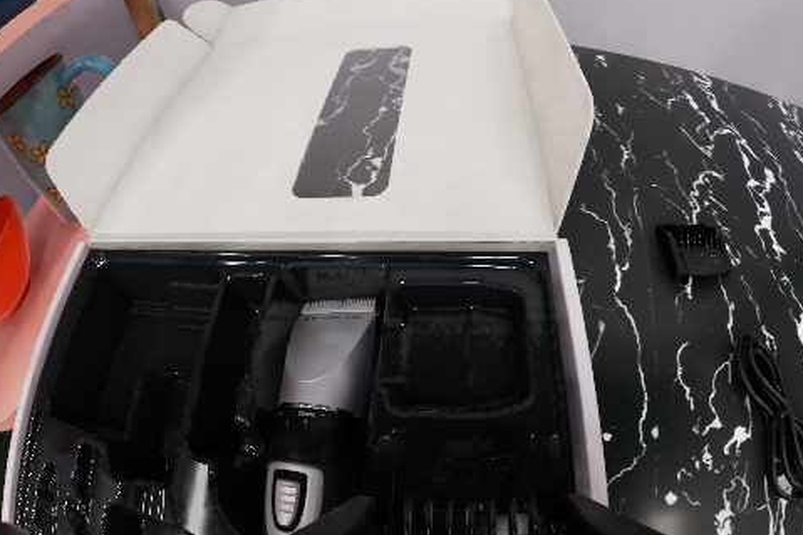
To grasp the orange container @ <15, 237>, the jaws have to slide left.
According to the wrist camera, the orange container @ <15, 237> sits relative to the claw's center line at 2.9 inches up.
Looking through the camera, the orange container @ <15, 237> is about 5.8 inches away.
